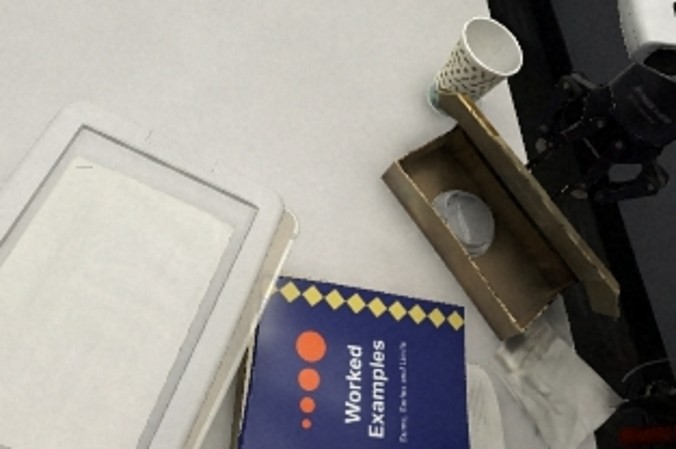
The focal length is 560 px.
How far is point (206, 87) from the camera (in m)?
0.66
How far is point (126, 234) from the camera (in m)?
0.44
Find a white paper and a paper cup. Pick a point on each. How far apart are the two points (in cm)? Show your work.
White paper: at (85, 277), depth ≈ 41.5 cm
Paper cup: at (465, 74), depth ≈ 70.2 cm
Difference across the image ≈ 43.9 cm
Depth difference = 70.2 - 41.5 = 28.7 cm
Total distance = √(difference across the image² + depth difference²) = √(43.9² + 28.7²) = 52.4 cm
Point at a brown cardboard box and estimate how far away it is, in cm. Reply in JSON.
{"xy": [523, 249], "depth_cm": 73.6}
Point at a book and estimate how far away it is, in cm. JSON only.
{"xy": [303, 374], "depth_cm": 52.9}
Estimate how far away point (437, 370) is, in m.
0.58
